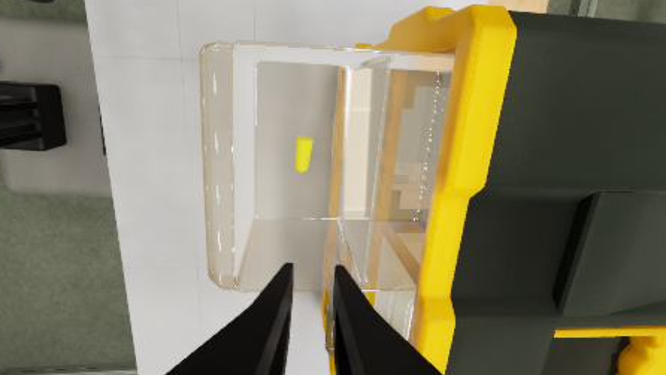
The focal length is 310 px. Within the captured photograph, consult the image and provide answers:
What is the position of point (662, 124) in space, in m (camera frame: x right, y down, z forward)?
(0.133, -0.027, 0.135)

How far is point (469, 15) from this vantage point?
0.12 m

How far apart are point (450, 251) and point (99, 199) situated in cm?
123.1

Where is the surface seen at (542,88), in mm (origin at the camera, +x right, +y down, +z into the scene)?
(79, -39, 122)

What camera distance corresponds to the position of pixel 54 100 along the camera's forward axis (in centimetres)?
71.2

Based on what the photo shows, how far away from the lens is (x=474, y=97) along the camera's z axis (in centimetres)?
11.8

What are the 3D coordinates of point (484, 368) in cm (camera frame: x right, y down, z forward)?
(7.4, 8.8, 16.7)

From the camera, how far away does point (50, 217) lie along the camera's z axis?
1.01 m

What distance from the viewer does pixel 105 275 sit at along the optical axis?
1117 mm

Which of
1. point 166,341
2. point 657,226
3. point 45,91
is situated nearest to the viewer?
point 657,226

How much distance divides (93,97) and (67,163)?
20.1cm

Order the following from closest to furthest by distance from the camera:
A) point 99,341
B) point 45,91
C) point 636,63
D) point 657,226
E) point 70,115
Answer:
1. point 636,63
2. point 657,226
3. point 45,91
4. point 70,115
5. point 99,341

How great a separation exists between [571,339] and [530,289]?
0.06 m

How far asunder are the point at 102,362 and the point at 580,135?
1684 millimetres

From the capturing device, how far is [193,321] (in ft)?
1.65

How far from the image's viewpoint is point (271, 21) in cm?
37.2

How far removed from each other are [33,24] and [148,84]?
0.64m

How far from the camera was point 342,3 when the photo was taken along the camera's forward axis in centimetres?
37.8

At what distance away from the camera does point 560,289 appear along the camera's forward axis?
0.535 ft

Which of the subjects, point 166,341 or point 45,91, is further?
point 45,91

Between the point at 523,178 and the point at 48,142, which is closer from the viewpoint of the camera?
the point at 523,178

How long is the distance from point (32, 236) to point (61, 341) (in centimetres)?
45.4

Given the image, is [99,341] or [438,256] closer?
[438,256]
